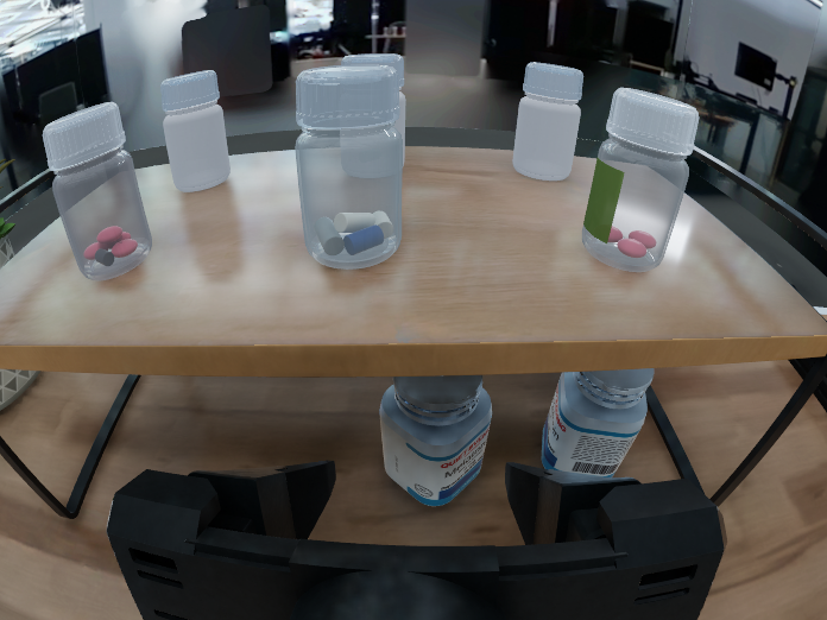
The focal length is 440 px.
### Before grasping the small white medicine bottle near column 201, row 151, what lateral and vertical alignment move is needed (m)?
0.113 meters to the left and 0.155 meters up

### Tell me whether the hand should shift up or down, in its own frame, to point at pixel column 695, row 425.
down

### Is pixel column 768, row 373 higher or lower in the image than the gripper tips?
higher

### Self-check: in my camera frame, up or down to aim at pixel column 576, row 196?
up

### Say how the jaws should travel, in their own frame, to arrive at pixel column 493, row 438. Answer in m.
0.043 meters to the right, 0.017 meters down and 0.074 meters forward

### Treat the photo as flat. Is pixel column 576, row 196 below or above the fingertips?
above

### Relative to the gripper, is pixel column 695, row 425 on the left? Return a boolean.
false

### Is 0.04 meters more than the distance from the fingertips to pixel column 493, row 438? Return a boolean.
false

